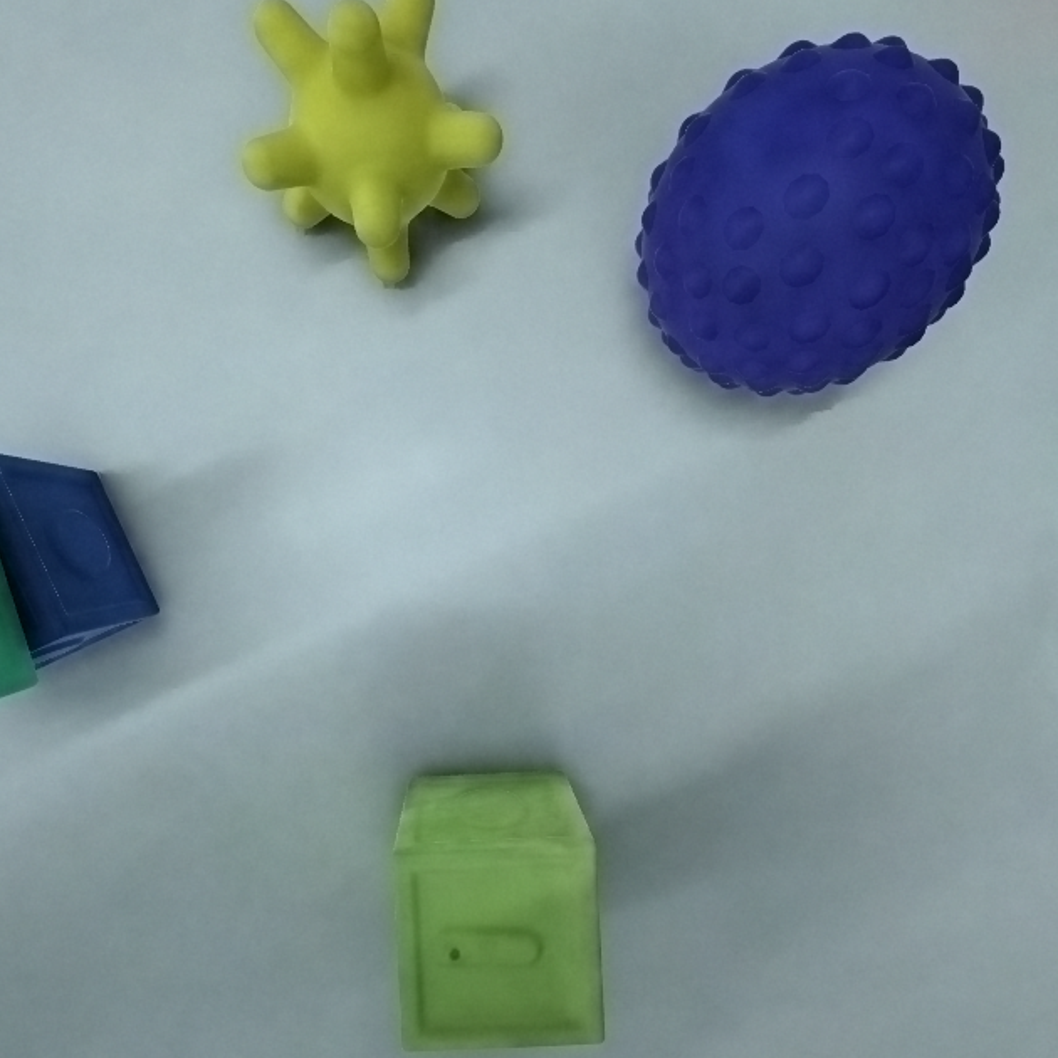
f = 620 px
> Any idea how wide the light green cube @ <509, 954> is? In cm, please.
5 centimetres
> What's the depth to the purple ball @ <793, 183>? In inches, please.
5 inches
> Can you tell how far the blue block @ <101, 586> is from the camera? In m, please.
0.19 metres
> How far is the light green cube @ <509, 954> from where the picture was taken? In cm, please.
16 centimetres
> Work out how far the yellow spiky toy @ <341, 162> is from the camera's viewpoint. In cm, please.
17 centimetres
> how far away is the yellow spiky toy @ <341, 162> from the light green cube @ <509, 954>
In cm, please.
22 centimetres
